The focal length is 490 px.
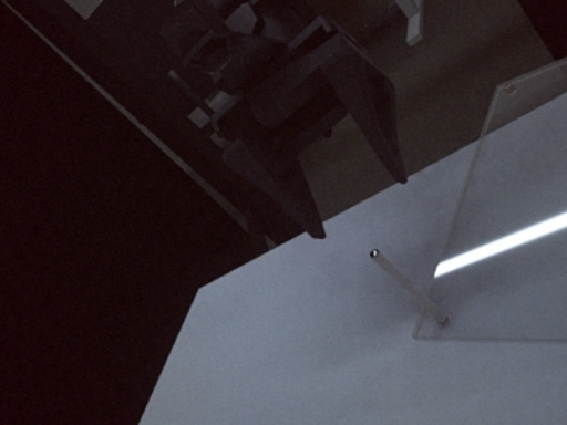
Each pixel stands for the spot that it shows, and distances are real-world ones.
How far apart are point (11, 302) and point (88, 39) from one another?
2.381 feet

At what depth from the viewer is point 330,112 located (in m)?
0.332

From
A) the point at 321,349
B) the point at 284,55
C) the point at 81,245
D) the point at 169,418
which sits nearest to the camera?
the point at 284,55

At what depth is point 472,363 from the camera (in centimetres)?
26.7

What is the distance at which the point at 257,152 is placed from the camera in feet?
1.031

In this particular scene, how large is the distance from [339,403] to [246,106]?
20.1 centimetres

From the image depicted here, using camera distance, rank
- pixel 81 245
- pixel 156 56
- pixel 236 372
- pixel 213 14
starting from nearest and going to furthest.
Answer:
1. pixel 213 14
2. pixel 236 372
3. pixel 81 245
4. pixel 156 56

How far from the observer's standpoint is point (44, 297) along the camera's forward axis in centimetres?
123.1

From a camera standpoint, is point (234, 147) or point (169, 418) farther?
point (169, 418)

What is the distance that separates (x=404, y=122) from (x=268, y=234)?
2.414 feet

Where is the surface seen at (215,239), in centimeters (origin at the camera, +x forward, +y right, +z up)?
(168.7, -23.3, -9.3)

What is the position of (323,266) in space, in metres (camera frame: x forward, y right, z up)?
(0.445, 0.036, -0.048)

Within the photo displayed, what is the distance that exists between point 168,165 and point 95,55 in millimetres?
416

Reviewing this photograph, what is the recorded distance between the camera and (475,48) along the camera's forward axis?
1.941 metres

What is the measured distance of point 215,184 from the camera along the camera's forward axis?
1.573m

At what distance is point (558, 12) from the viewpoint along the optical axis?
0.595m

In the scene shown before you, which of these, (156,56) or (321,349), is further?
(156,56)

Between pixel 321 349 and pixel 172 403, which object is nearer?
pixel 321 349

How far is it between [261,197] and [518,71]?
92.9cm

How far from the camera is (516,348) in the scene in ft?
0.833

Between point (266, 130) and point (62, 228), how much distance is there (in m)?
1.115

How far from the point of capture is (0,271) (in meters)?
1.177

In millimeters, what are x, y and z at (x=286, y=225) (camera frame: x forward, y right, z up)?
(1657, 9, -43)
